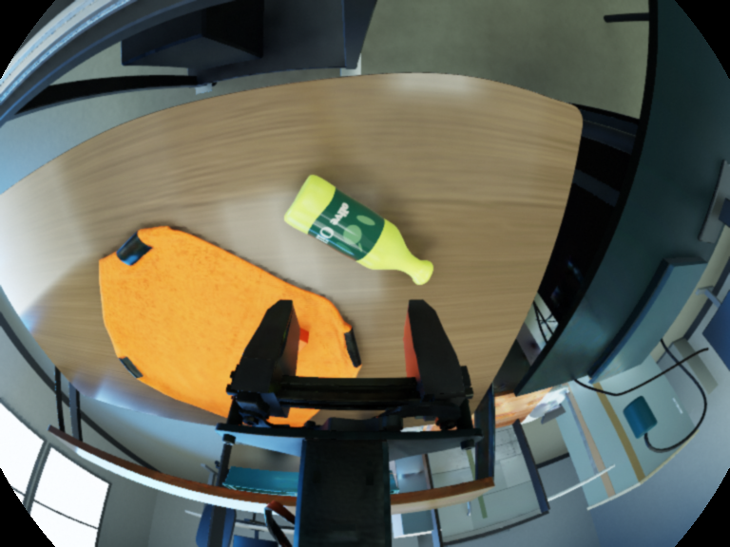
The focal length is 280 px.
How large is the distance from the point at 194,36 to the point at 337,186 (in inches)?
14.75

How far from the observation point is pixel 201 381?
293 mm

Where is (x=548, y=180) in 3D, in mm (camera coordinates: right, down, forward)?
(140, -71, 178)

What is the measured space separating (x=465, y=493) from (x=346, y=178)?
14.39 inches

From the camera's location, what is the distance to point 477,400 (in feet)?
1.163

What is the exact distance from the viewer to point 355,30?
0.239m

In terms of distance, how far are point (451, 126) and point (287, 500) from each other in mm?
406

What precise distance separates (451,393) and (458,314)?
0.166 meters

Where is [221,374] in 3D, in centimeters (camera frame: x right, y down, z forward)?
(-16.4, 11.6, 28.4)

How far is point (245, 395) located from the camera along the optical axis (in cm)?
9.5

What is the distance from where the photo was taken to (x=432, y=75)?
0.138 meters

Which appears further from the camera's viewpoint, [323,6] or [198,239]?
[323,6]

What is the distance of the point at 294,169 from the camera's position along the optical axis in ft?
0.552

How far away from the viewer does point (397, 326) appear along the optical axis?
25.3 centimetres

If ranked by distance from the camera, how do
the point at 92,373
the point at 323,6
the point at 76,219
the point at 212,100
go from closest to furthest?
the point at 212,100 → the point at 76,219 → the point at 92,373 → the point at 323,6

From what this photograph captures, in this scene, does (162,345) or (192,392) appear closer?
(162,345)

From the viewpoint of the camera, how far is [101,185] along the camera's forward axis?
153 mm
